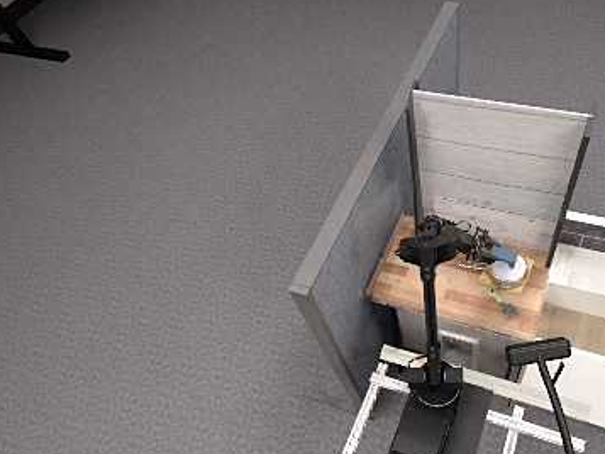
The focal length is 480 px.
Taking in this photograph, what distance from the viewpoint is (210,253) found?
7.266 ft

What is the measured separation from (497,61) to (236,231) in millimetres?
1636

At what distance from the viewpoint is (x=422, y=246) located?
31.54 inches

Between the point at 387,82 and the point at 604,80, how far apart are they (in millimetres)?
1099

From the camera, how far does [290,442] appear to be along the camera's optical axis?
1.58 metres

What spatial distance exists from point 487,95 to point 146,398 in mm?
2076

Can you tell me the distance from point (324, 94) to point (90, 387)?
1.80 m

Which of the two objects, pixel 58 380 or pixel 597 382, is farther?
pixel 58 380

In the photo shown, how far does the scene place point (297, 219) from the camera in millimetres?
2209

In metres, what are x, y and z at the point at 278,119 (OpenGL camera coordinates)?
(-0.100, 0.554, -2.684)

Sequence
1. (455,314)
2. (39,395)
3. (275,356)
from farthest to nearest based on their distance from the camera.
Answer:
(39,395) > (275,356) > (455,314)

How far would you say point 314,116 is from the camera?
2631mm

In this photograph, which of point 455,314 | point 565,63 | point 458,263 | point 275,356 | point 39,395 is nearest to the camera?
point 455,314

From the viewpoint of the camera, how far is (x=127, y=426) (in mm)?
1794

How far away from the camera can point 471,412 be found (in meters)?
0.91

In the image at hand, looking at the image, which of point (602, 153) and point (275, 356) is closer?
point (275, 356)

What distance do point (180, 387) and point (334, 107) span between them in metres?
1.59

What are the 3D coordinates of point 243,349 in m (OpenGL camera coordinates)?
(-0.217, -0.476, -1.862)

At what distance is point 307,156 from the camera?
2.45m

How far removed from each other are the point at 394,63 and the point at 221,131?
101.5 centimetres

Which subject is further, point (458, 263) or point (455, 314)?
point (458, 263)

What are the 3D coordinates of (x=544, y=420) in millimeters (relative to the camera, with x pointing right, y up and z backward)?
(783, -625, -1382)

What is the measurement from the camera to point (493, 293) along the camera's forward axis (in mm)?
1057
